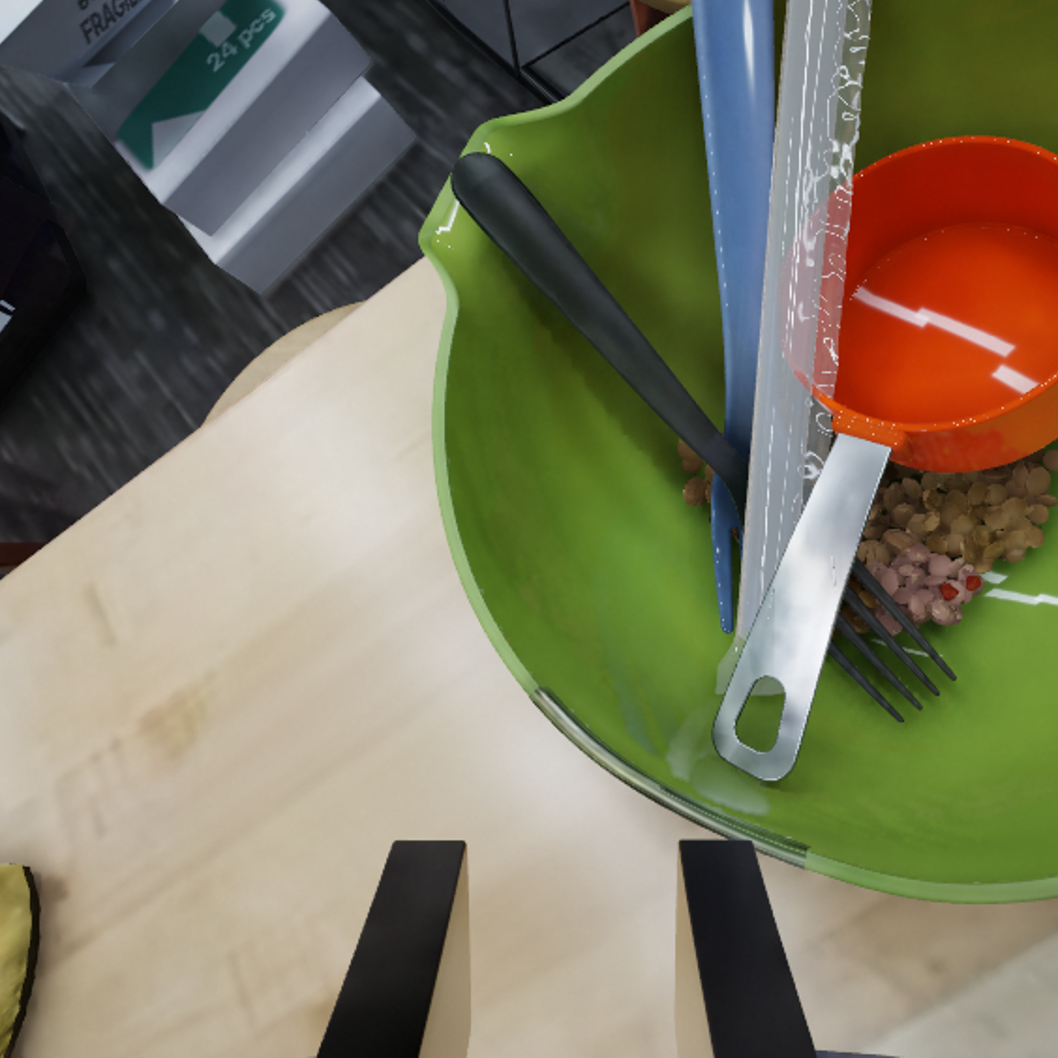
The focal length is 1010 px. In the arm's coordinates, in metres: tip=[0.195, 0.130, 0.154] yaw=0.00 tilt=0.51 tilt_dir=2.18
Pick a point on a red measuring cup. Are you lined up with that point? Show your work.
Red measuring cup: pixel (944, 295)
Where the gripper would land: (731, 833)
Offset right in the picture ≈ 0.047 m
Offset up in the picture ≈ 0.123 m
Picture right, in the arm's axes = (cos(yaw), sin(yaw)) = (cos(0.00), sin(0.00)) = (1.000, 0.000)
Picture up, in the arm's axes = (-sin(yaw), cos(yaw)) = (0.000, 1.000)
Move = offset right × picture right + offset up × picture up = 0.047 × (1.000, 0.000) + 0.123 × (0.000, 1.000) = (0.047, 0.123) m
Target = tip + move = (0.195, 0.130) + (0.047, 0.123) = (0.242, 0.253) m
Distance to move = √(0.047² + 0.123²) = 0.132 m
Lined up (within 0.02 m)? 0.132 ≥ 0.02, so no
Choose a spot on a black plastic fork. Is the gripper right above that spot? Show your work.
Black plastic fork: pixel (586, 312)
Where the gripper would land: (731, 833)
Offset right in the picture ≈ -0.035 m
Offset up in the picture ≈ 0.112 m
Picture right, in the arm's axes = (cos(yaw), sin(yaw)) = (cos(0.00), sin(0.00)) = (1.000, 0.000)
Picture up, in the arm's axes = (-sin(yaw), cos(yaw)) = (0.000, 1.000)
Move = offset right × picture right + offset up × picture up = -0.035 × (1.000, 0.000) + 0.112 × (0.000, 1.000) = (-0.035, 0.112) m
Target = tip + move = (0.195, 0.130) + (-0.035, 0.112) = (0.160, 0.242) m
Distance to move = √((-0.035)² + 0.112²) = 0.117 m
Lined up (within 0.02 m)? 0.117 ≥ 0.02, so no
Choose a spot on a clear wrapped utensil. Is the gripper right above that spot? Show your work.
Clear wrapped utensil: pixel (813, 181)
Where the gripper would land: (731, 833)
Offset right in the picture ≈ 0.020 m
Offset up in the picture ≈ 0.130 m
Picture right, in the arm's axes = (cos(yaw), sin(yaw)) = (cos(0.00), sin(0.00)) = (1.000, 0.000)
Picture up, in the arm's axes = (-sin(yaw), cos(yaw)) = (0.000, 1.000)
Move = offset right × picture right + offset up × picture up = 0.020 × (1.000, 0.000) + 0.130 × (0.000, 1.000) = (0.020, 0.130) m
Target = tip + move = (0.195, 0.130) + (0.020, 0.130) = (0.215, 0.260) m
Distance to move = √(0.020² + 0.130²) = 0.132 m
Lined up (within 0.02 m)? 0.132 ≥ 0.02, so no
